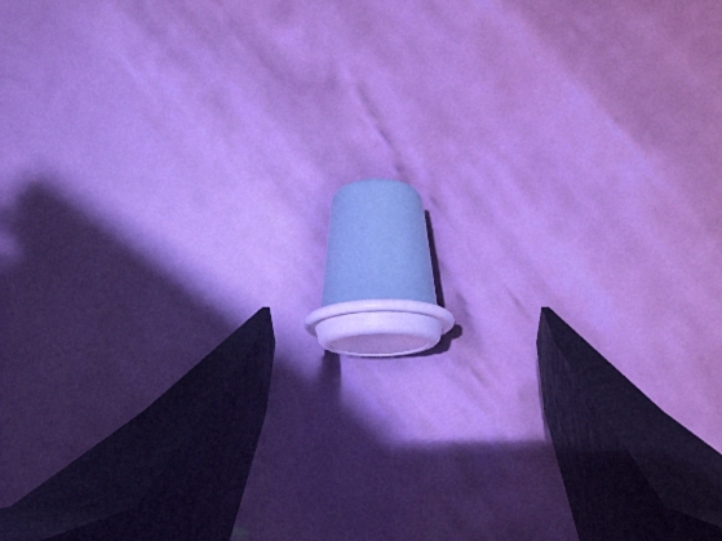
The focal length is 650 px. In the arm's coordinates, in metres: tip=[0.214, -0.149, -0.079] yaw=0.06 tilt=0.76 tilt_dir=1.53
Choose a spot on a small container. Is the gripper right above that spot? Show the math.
Small container: at (388, 240)
Spot straight below the gripper: (400, 334)
Offset right in the picture ~ -0.004 m
Offset up in the picture ~ 0.023 m
Picture right, in the arm's axes = (cos(yaw), sin(yaw)) = (cos(0.06), sin(0.06)) = (0.998, 0.060)
Picture up, in the arm's axes = (-sin(yaw), cos(yaw)) = (-0.060, 0.998)
Move = offset right * picture right + offset up * picture up = -0.004 * (0.998, 0.060) + 0.023 * (-0.060, 0.998) = (-0.005, 0.023) m
Target = tip + move = (0.214, -0.149) + (-0.005, 0.023) = (0.209, -0.126) m
Length of the move = sqrt((-0.005)**2 + 0.023**2) = 0.024 m
Lined up (within 0.02 m)? 0.024 >= 0.02, so no
